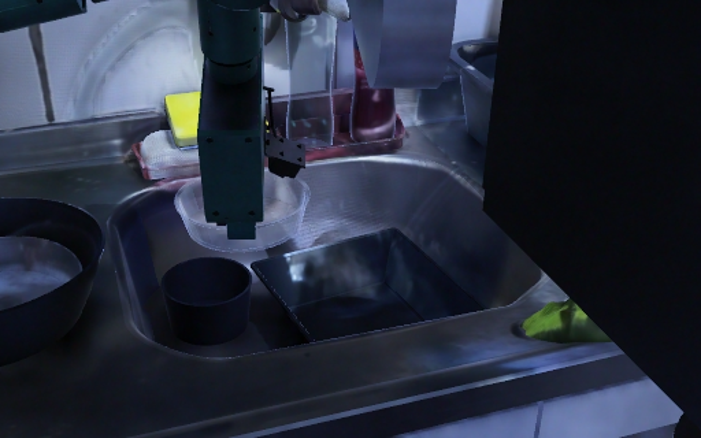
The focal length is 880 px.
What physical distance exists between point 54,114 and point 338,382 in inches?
20.55

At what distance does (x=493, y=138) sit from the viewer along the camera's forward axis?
0.369 meters

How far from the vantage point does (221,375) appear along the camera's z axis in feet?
2.323

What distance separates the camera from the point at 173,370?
2.338 feet

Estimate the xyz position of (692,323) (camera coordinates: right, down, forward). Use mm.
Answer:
(103, 31, 266)

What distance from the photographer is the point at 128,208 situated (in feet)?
3.123

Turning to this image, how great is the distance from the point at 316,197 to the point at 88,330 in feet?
1.267

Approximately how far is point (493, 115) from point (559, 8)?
0.066 metres

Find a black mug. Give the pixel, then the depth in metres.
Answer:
(204,303), 1.015 metres

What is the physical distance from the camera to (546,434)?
0.785 meters

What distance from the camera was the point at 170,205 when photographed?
1.011m

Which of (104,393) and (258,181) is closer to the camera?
(258,181)

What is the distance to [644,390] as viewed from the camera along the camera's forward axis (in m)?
0.802

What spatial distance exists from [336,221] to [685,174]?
841 mm

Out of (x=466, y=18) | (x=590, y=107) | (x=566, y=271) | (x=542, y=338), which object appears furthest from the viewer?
(x=466, y=18)

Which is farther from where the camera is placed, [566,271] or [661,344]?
[566,271]

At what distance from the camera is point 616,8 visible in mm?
278

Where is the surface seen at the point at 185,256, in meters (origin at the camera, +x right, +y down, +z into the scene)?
(-0.194, 0.044, 1.042)
